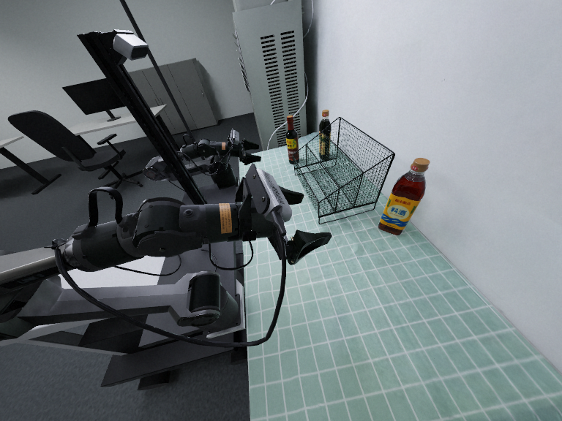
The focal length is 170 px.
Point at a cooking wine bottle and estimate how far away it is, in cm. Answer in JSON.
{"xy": [407, 191], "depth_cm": 45.9}
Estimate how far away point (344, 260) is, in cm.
54.5
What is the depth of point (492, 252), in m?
0.39
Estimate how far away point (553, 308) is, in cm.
31.9
